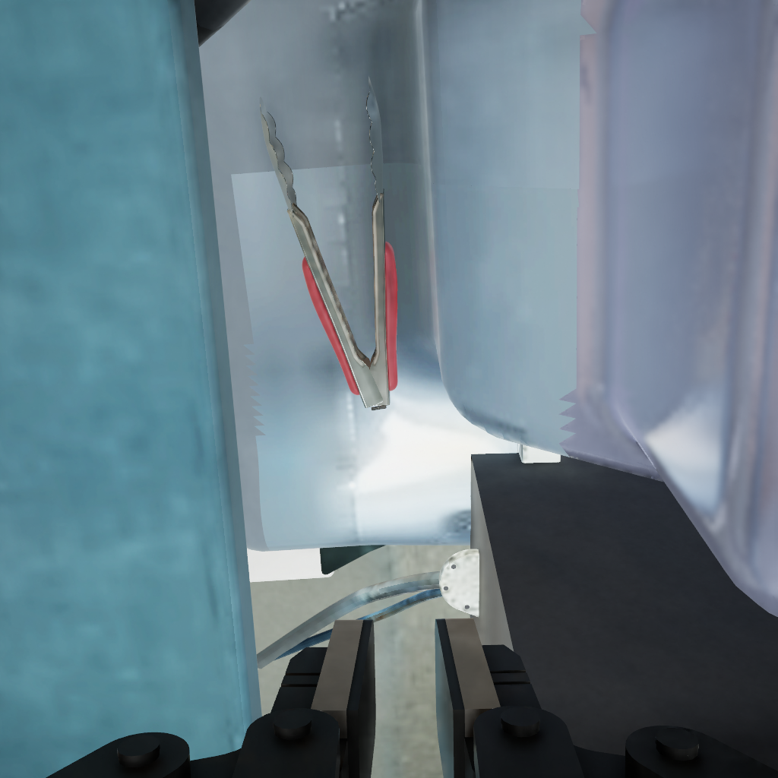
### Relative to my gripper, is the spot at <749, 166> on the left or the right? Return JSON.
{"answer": "right"}

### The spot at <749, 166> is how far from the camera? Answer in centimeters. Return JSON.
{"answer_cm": 22.0}

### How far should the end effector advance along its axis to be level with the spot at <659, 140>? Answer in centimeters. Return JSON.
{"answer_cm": 16.1}

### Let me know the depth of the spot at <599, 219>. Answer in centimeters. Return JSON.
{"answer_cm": 37.3}

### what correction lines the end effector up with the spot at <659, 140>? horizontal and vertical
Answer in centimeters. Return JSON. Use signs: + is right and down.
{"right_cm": 8.9, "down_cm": -12.2}

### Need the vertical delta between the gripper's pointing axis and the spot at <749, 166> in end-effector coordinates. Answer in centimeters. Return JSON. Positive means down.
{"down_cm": -10.2}

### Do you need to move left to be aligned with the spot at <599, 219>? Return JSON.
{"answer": false}

